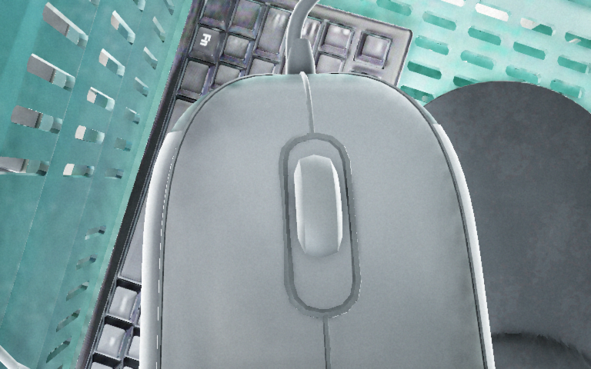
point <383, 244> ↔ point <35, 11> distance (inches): 6.0
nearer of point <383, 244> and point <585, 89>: point <383, 244>
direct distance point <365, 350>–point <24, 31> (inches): 6.2
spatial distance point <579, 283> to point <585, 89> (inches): 5.1
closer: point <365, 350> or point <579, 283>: point <365, 350>
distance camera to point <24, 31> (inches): 7.4
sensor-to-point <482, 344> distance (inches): 3.5
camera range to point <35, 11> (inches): 7.5
